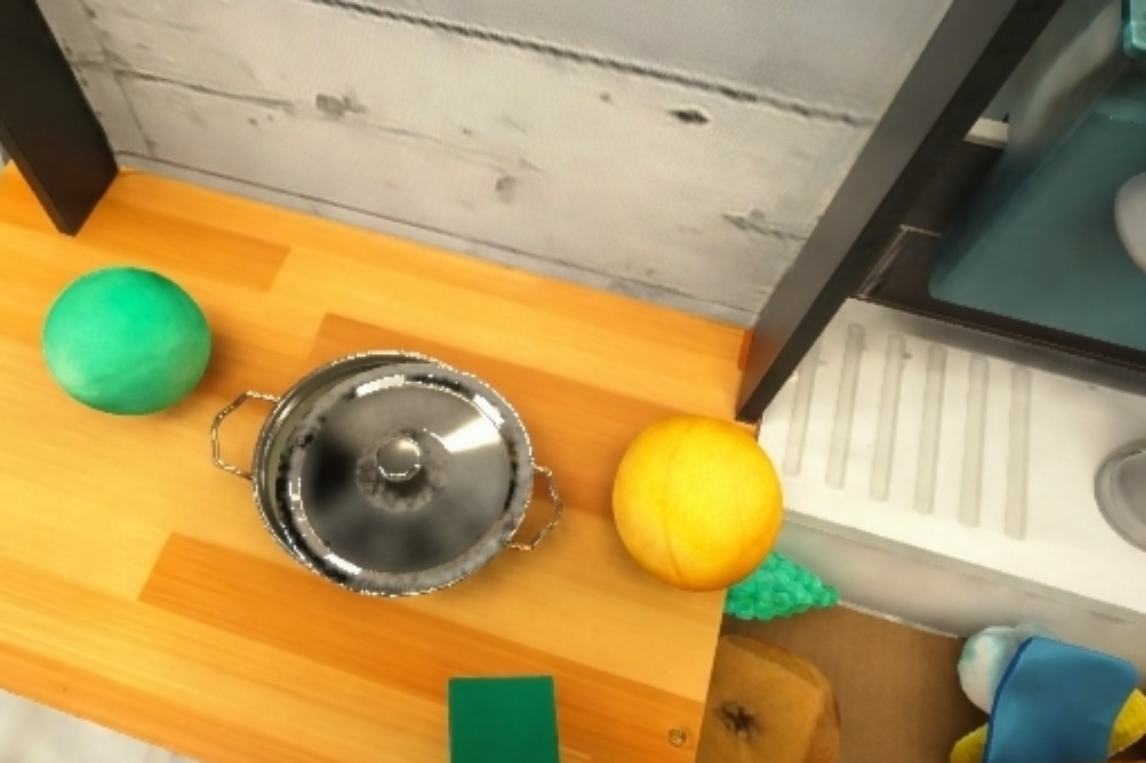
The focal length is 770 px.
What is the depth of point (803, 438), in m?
0.335
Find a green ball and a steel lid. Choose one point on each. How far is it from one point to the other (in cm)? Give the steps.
Green ball: pixel (108, 328), depth ≈ 28.9 cm
Steel lid: pixel (386, 476), depth ≈ 28.1 cm
Gap in the image plane ≈ 11.9 cm
Depth gap = 28.9 − 28.1 = 0.8 cm
Total distance = √(gap in the image plane² + depth gap²) = √(11.9² + 0.8²) = 11.9 cm
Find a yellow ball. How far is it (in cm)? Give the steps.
Position in the image: (694, 488)
Edge pixels: (697, 415), (697, 592)
Apparent span = 592 − 415 = 177 px
Physical span ≈ 6.5 cm
Depth = focal length × physical span / apparent span = 770 × 6.5 / 177 = 28.3 cm
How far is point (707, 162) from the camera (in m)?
0.285
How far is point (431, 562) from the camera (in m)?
0.276
